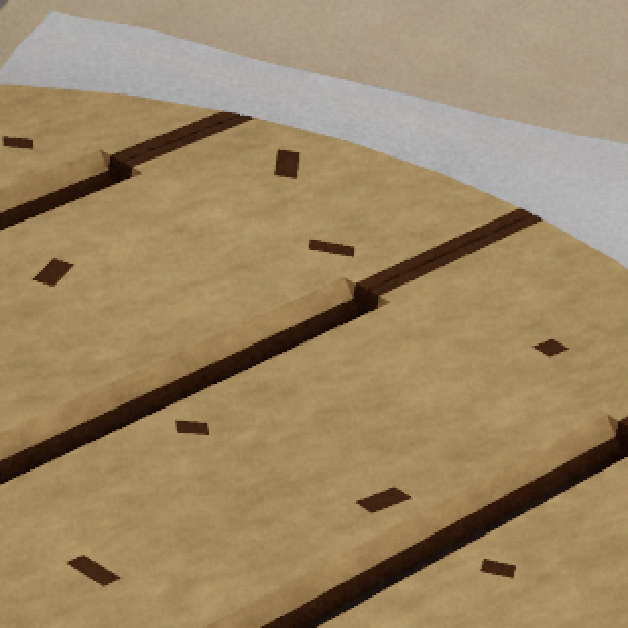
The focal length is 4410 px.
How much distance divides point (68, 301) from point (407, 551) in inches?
2.45

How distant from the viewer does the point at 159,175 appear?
590mm

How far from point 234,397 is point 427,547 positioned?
3.4 centimetres

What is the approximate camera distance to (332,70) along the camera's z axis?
695 millimetres

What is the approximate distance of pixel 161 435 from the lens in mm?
530

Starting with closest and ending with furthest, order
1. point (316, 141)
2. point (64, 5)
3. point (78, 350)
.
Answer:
1. point (78, 350)
2. point (316, 141)
3. point (64, 5)

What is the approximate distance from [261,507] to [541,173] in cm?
12.8

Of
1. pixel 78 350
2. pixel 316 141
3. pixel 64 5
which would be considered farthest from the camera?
pixel 64 5

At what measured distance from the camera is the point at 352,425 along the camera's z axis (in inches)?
21.24

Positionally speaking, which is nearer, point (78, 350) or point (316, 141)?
point (78, 350)

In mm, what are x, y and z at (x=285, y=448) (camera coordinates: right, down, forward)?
(-3, 16, 532)

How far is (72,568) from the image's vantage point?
50.1 cm

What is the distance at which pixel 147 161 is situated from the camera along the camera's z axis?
1.946 feet

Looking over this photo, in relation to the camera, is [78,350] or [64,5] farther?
[64,5]

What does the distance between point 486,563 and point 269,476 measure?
1.14 inches

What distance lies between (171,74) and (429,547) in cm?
13.9

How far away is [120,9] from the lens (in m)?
0.702

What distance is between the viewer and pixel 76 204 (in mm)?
579

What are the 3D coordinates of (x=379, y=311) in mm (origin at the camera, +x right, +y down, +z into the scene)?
(8, 0, 566)

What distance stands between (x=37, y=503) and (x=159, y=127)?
10.3 cm

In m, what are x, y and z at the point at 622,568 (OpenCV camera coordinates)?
(0.036, 0.030, 0.520)

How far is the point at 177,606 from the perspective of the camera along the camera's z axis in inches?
19.58
